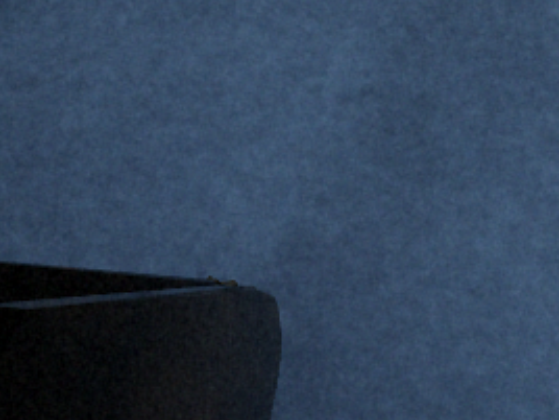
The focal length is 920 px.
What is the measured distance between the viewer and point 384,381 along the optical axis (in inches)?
6.76

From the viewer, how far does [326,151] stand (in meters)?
0.185

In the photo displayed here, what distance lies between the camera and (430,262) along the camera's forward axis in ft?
0.578

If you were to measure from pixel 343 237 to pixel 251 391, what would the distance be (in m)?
0.082

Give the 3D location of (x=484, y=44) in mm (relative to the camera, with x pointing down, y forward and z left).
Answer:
(-34, 185, -43)

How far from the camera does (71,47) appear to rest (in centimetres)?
20.0

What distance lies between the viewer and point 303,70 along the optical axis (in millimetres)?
190

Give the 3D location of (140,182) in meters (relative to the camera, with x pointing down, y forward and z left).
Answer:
(-0.006, 0.191, 0.027)

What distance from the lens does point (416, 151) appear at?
0.598 ft

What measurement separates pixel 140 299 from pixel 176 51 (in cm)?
14.0

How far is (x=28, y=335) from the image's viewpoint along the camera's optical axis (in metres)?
0.045

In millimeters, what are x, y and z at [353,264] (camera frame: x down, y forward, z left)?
(10, 178, -15)

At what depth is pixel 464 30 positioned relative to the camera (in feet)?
0.612

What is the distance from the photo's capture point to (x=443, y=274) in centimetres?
17.5
